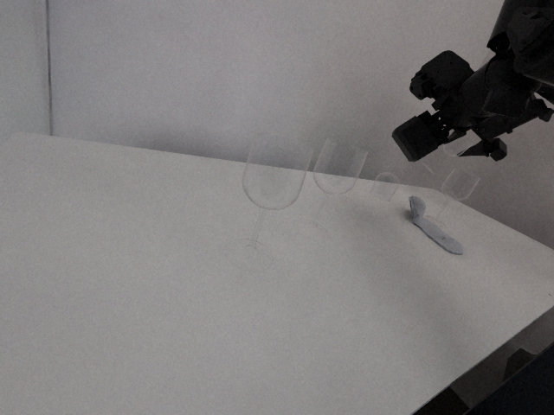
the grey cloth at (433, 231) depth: 51.4 centimeters
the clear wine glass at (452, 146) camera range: 73.7 centimeters
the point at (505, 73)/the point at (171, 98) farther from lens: the point at (171, 98)
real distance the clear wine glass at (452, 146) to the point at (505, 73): 56.6 centimeters
